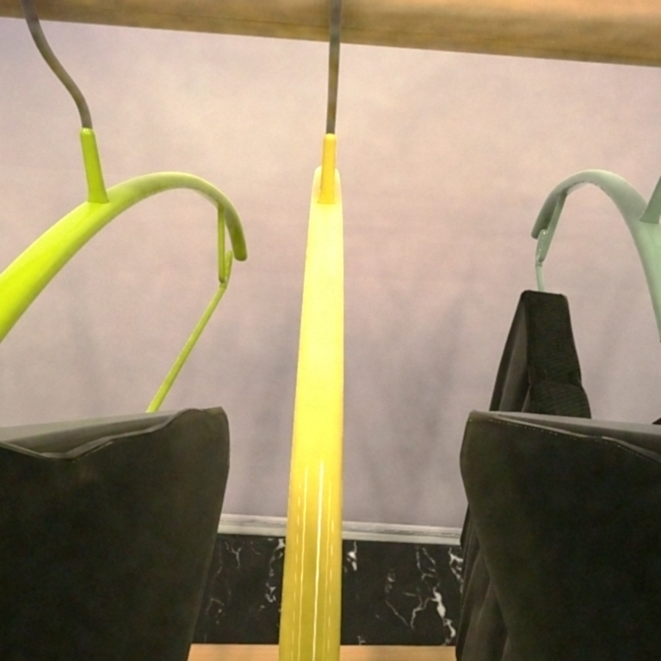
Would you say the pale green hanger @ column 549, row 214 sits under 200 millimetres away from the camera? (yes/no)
No

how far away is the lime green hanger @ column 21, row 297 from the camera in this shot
137 millimetres

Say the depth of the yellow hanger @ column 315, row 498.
109 millimetres

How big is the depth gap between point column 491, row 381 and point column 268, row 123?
137 millimetres

